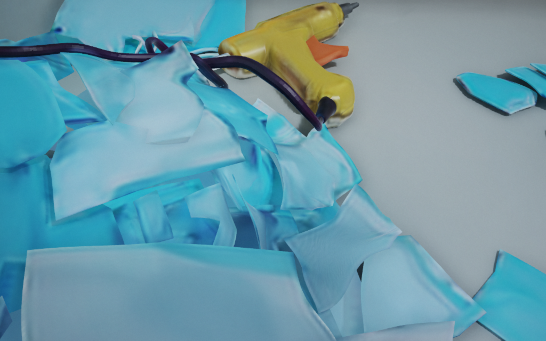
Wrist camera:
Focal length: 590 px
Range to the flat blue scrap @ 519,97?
37.4 cm
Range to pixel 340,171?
31.2 cm
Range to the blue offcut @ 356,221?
24.7 cm
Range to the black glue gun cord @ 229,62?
29.3 cm
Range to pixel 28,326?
15.1 cm
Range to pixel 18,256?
18.0 cm
